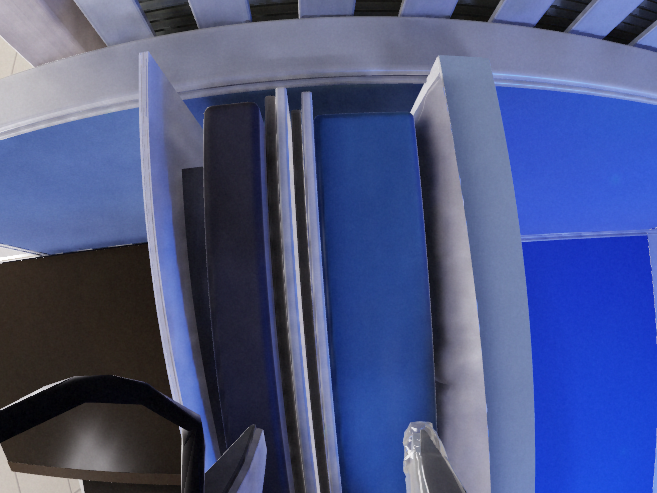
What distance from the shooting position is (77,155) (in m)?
0.238

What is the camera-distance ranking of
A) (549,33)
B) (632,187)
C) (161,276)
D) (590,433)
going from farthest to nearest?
(590,433), (632,187), (549,33), (161,276)

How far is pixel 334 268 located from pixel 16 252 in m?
1.697

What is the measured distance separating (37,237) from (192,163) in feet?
1.210

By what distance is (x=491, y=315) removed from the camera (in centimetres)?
16.0

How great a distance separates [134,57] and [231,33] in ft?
0.158

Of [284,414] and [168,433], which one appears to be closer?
[284,414]

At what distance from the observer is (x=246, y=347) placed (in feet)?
0.417

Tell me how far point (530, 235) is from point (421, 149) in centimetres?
69.1

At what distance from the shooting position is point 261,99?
0.208 metres

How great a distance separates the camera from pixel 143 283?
0.519 m

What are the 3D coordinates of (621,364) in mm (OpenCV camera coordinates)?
(615, 240, 754)

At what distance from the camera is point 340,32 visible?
18.8 cm

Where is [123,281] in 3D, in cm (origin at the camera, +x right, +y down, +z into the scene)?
(-26.2, 4.0, 51.9)

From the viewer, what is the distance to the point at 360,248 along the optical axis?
6.33 inches

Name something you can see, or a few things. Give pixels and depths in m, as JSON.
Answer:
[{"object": "long black slab", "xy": [240, 392], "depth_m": 0.126}]

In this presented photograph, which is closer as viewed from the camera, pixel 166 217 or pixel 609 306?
pixel 166 217

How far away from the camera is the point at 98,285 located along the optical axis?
519 millimetres
